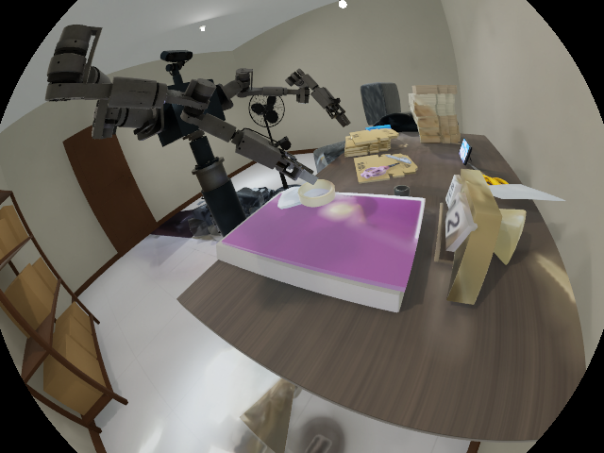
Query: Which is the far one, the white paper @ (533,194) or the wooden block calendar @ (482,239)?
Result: white paper
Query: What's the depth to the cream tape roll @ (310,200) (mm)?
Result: 506
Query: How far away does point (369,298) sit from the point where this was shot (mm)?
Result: 300
